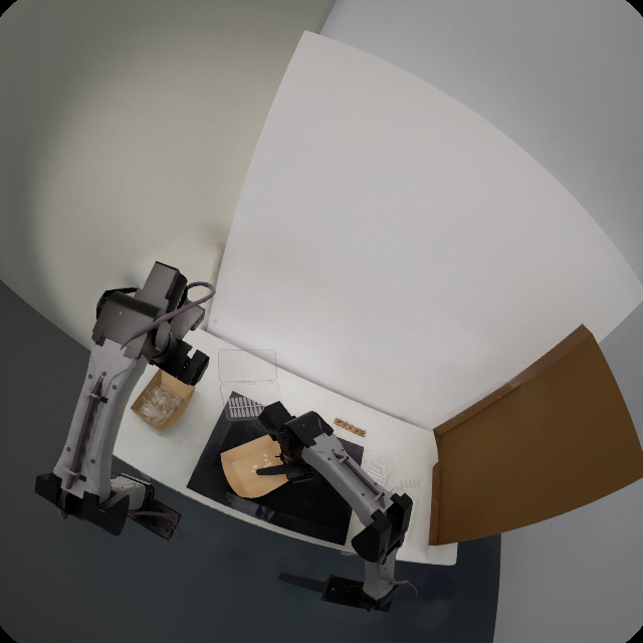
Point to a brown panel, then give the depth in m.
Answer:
(493, 472), 0.744 m

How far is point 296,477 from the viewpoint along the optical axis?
636mm

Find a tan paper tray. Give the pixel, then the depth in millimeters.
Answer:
[253,484], 706 millimeters

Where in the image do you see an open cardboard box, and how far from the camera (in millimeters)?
[164, 377], 791 millimeters

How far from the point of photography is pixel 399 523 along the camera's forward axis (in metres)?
0.454

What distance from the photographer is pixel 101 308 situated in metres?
0.295

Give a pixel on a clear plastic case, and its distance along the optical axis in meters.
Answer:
(232, 360), 0.905 meters

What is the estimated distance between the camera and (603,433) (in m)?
0.473

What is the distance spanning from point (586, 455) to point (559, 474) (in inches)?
3.43

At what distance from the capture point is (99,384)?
25.8 cm

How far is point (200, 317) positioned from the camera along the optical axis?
507 mm

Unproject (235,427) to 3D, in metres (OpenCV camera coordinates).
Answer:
(-0.244, 0.301, 0.808)

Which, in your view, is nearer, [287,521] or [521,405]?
[287,521]

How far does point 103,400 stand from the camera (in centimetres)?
25.6

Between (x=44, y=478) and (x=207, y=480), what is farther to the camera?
(x=207, y=480)

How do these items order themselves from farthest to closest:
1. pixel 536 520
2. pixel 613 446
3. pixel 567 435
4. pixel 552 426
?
1. pixel 552 426
2. pixel 567 435
3. pixel 536 520
4. pixel 613 446

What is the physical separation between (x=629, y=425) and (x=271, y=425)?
82.8 centimetres

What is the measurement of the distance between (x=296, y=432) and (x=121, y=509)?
321mm

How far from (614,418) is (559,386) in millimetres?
224

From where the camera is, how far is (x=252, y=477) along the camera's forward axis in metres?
0.727

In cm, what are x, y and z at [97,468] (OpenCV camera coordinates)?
(-23.4, 15.4, 23.3)
